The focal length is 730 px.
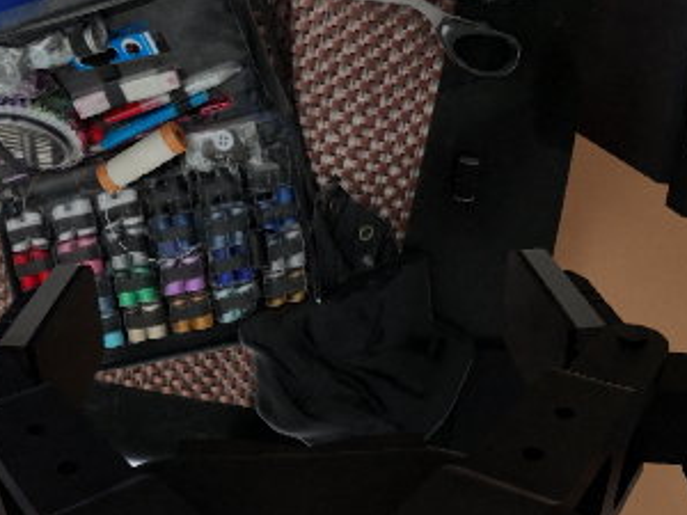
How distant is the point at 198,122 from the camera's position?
421 mm

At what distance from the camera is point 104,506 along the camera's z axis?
0.214 ft

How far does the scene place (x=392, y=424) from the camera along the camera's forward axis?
49.9 cm

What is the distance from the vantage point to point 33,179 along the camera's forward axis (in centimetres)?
43.1

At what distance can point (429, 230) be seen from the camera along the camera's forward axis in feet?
1.559

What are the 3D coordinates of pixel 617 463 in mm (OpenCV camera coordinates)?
(35, 28, 89)

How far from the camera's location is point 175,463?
0.085m

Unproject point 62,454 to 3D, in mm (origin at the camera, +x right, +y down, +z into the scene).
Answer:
(-31, 23, 76)

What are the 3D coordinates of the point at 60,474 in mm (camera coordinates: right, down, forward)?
(-30, 24, 73)

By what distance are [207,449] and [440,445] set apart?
0.478m

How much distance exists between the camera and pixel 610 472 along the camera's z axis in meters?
0.087

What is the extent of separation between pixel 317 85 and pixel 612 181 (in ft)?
3.349

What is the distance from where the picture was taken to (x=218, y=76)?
1.273 ft

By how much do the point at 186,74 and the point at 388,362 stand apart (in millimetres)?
216

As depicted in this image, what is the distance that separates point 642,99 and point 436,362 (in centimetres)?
24.3

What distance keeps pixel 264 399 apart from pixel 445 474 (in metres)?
0.420

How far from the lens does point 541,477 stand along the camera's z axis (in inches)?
2.85
